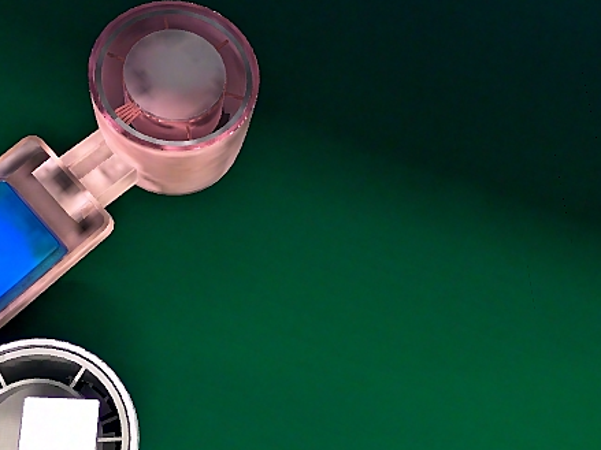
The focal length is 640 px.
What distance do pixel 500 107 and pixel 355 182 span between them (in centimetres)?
8.7

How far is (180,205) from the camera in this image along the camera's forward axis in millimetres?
272

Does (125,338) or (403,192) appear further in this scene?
(403,192)

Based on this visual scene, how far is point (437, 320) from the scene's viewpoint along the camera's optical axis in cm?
28.0

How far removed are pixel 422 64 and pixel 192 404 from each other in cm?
19.3

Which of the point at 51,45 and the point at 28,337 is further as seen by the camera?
the point at 51,45

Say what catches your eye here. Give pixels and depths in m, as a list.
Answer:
- pink handheld fan (0, 220): 0.228 m

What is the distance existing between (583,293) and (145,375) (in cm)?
19.6

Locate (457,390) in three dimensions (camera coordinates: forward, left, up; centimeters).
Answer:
(27.2, -6.5, -6.9)

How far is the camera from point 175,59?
0.764ft

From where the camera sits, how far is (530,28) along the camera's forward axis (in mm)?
340

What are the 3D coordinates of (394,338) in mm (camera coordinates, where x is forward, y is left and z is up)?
(273, -39, -48)

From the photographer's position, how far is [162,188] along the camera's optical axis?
10.14 inches

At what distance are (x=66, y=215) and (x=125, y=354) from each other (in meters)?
0.059

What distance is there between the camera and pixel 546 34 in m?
0.341

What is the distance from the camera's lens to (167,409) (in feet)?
0.805

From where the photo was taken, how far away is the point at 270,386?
256 millimetres

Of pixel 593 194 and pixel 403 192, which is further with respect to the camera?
pixel 593 194
